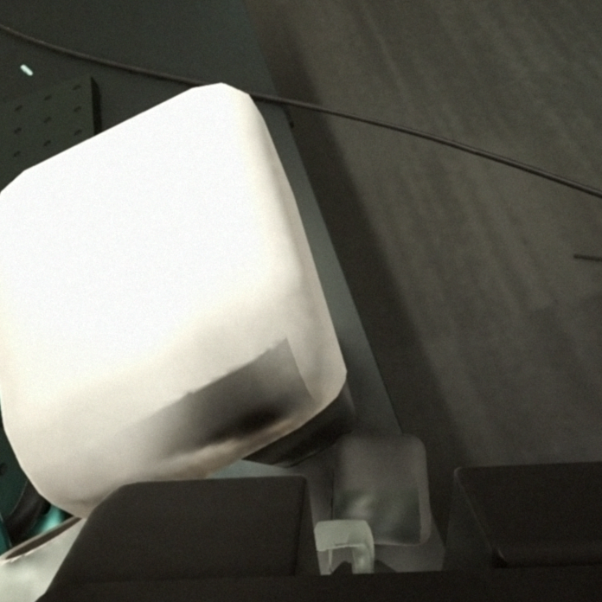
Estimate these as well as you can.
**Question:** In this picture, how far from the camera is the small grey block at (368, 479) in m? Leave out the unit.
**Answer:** 0.180

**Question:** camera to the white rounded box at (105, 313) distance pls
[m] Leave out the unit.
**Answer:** 0.078

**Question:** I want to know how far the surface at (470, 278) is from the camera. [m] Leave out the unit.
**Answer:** 1.044

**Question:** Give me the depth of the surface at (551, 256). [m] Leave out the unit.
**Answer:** 1.027

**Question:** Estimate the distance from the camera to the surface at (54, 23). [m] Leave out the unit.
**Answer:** 0.441

